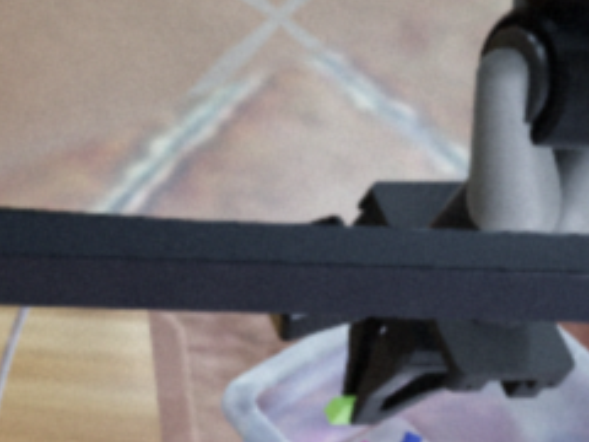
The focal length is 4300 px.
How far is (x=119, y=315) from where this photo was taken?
203.9cm

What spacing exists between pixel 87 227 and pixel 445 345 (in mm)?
340

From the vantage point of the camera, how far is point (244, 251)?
1501 mm

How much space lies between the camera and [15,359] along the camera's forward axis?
2008 mm

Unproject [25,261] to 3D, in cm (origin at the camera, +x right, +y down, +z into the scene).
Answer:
(-9.2, 1.4, 147.7)

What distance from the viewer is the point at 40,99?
8.814ft

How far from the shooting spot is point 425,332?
1820 mm

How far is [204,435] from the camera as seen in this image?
204.0cm

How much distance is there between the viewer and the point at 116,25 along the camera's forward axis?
8.980 ft

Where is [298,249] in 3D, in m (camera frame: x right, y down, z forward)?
(0.001, 0.010, 1.508)

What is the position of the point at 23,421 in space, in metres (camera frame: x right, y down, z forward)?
(-0.126, 0.093, 1.989)

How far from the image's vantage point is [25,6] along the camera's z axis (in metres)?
2.73

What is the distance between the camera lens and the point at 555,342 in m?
1.83
